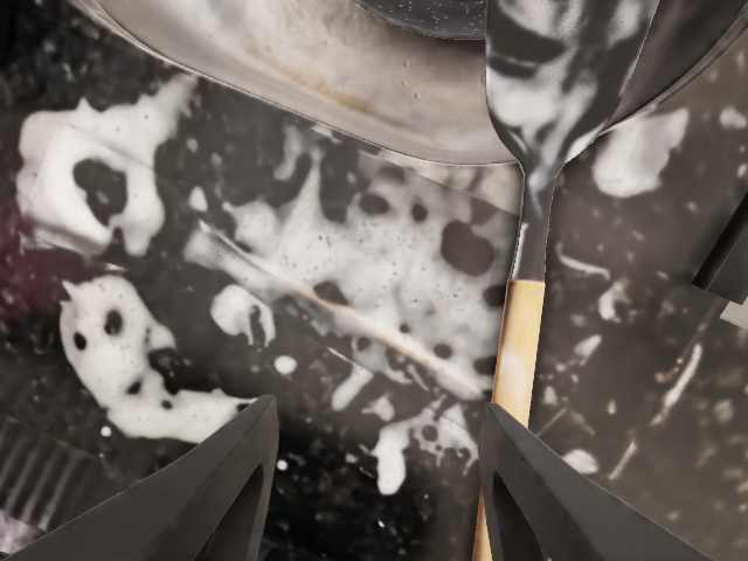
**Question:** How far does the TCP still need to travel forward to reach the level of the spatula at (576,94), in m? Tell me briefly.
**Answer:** I'd say 0.142 metres.

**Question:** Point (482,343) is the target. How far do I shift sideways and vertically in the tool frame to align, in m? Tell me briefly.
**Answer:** Move the gripper 0.053 metres right and 0.067 metres down.

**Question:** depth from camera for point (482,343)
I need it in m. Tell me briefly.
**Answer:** Its depth is about 0.262 metres.

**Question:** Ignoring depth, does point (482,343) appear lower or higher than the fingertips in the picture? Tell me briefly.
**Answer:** In the picture, point (482,343) appears higher than the fingertips.

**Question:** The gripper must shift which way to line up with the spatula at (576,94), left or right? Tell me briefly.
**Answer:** Right for the spatula at (576,94).

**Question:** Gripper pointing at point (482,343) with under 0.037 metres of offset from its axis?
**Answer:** No.

